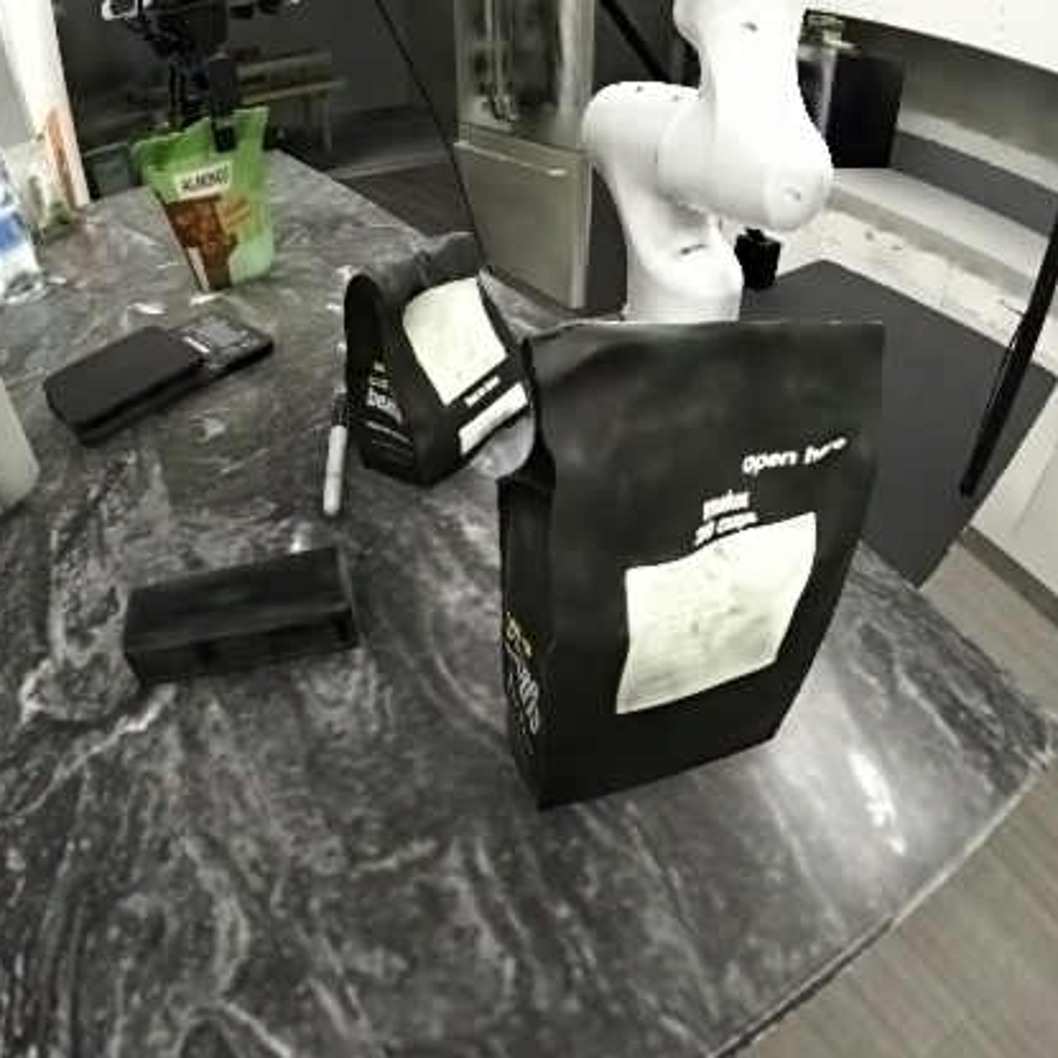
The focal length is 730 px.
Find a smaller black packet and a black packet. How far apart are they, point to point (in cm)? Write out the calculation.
Smaller black packet: pixel (439, 414), depth ≈ 43.5 cm
Black packet: pixel (623, 539), depth ≈ 21.8 cm
Gap across the image ≈ 12.1 cm
Depth gap = 43.5 - 21.8 = 21.7 cm
Straight-line distance = sqrt(gap across the image^2 + depth gap^2) = sqrt(12.1^2 + 21.7^2) = 24.8 cm
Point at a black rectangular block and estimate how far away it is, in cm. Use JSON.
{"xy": [291, 597], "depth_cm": 35.2}
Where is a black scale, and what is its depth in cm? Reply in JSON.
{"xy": [164, 368], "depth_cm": 53.6}
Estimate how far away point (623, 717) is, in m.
0.26
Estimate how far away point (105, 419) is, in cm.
50.5
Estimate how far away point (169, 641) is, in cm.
33.0
